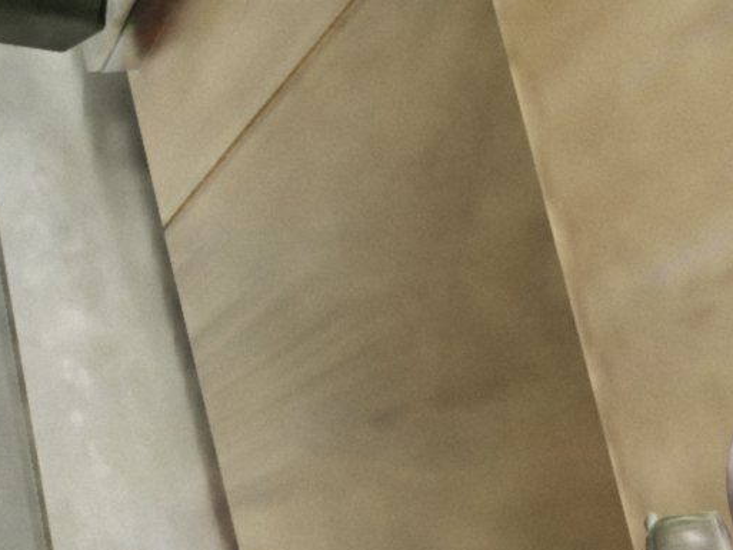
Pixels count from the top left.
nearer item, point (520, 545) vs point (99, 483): point (520, 545)
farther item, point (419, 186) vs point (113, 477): point (113, 477)
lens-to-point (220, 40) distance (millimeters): 677
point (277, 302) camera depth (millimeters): 663
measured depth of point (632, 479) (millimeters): 236
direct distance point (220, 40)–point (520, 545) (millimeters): 299
